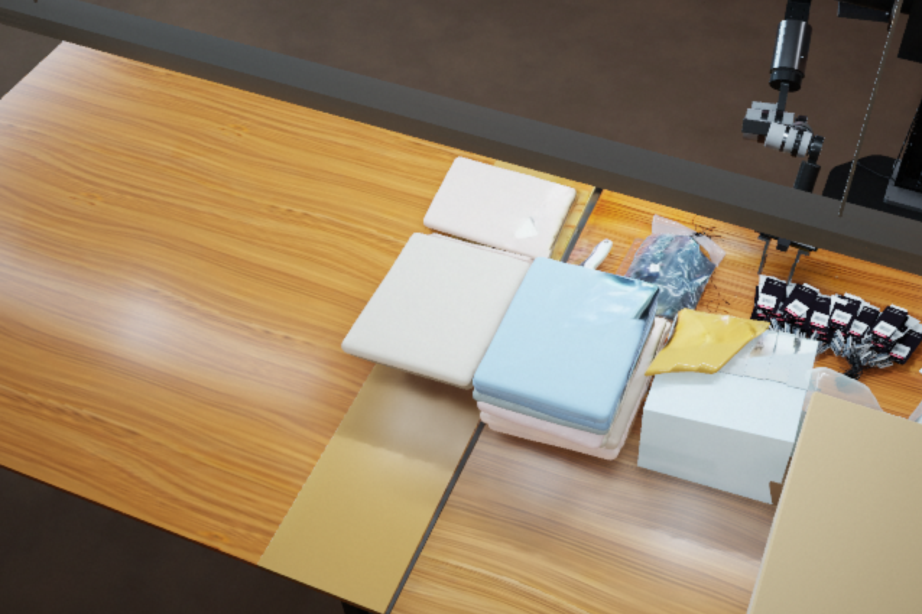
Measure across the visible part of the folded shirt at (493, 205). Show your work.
True size ≈ 31.6 cm
Endpoints: (439, 189), (563, 226)
Size in pixels = √((563 − 439)² + (226 − 189)²) = 129 px
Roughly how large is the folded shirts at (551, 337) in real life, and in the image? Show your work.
True size ≈ 26.6 cm
Endpoints: (501, 323), (635, 363)
Size in pixels = √((635 − 501)² + (363 − 323)²) = 140 px
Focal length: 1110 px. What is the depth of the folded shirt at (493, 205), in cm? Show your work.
Distance = focal length × true size / size in pixels = 1110 × 31.6 / 129 = 271.9 cm
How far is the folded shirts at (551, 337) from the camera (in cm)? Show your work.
Distance = focal length × true size / size in pixels = 1110 × 26.6 / 140 = 210.9 cm
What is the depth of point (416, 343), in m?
2.162
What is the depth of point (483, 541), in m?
2.082
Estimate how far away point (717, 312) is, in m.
2.451
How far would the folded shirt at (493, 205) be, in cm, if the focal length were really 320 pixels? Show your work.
Distance = focal length × true size / size in pixels = 320 × 31.6 / 129 = 78.4 cm
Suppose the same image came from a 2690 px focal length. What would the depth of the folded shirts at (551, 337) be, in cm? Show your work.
Distance = focal length × true size / size in pixels = 2690 × 26.6 / 140 = 511.1 cm
